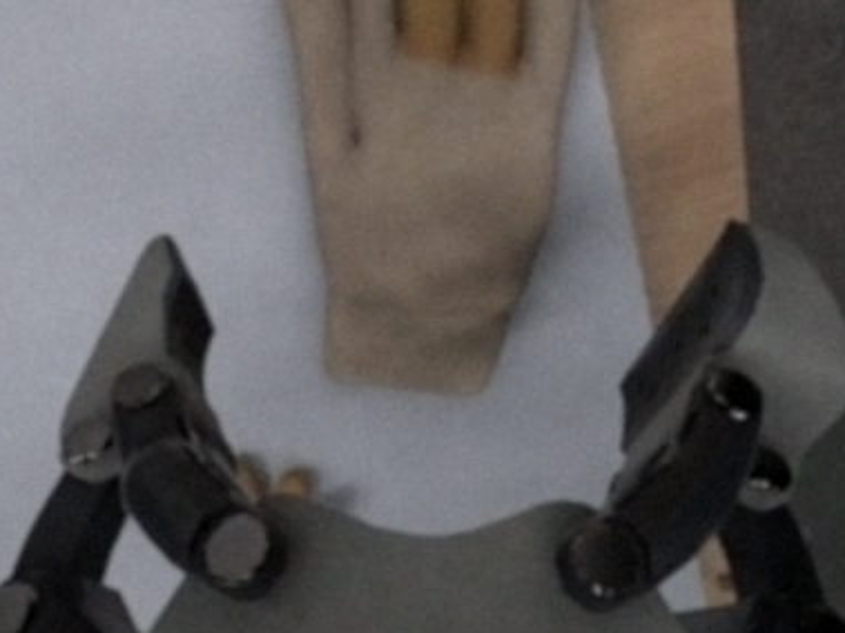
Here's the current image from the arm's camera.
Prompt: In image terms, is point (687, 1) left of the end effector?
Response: no

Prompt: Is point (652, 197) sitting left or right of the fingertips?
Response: right

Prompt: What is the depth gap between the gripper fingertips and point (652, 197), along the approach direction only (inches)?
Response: 2.7 inches

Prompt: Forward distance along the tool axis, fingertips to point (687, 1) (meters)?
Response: 0.089 meters

